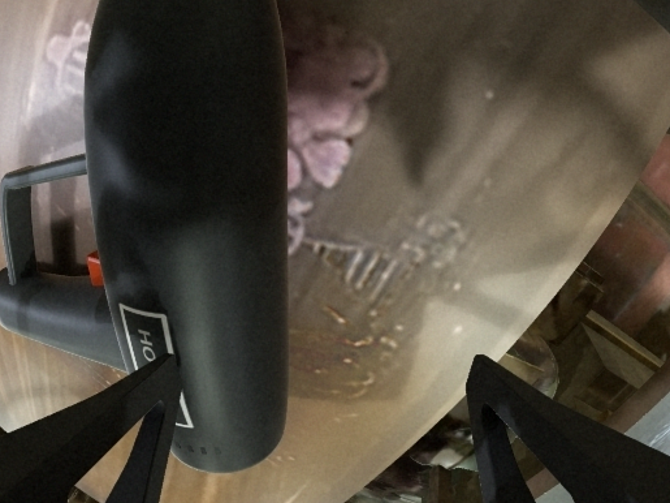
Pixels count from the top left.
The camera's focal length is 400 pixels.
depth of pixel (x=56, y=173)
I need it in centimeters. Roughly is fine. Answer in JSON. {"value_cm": 14}
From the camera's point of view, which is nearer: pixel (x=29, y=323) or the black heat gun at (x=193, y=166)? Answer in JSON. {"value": "black heat gun at (x=193, y=166)"}
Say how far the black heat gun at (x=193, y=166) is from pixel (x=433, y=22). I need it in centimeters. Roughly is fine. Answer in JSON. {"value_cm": 10}
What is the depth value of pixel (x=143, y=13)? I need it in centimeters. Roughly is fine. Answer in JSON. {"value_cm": 8}
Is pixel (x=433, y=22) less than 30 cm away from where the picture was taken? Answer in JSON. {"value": true}
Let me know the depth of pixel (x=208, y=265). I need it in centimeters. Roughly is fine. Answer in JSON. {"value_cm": 11}
